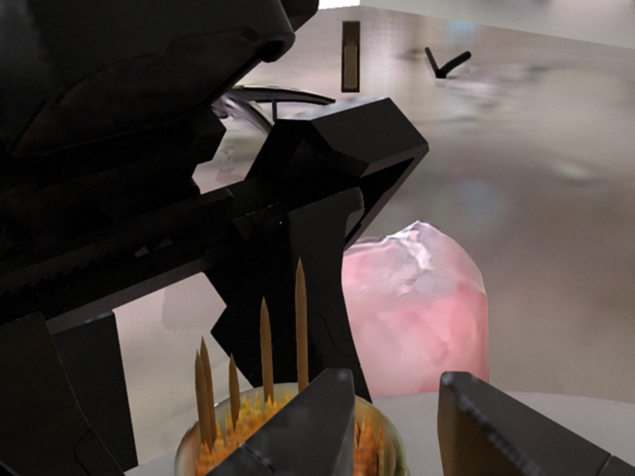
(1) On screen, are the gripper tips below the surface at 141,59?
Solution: yes
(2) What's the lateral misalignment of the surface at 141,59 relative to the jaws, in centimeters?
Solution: 3.9 cm to the left
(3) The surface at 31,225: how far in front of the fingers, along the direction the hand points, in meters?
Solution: around 0.045 m
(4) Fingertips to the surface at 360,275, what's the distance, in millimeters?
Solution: around 419 mm
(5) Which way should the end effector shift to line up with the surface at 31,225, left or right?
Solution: left
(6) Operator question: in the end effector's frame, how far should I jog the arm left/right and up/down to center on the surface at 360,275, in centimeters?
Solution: 1.3 cm to the right; 11.3 cm down
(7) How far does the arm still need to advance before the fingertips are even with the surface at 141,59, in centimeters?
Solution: around 1.2 cm
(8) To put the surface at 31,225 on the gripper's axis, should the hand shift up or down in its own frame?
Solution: up
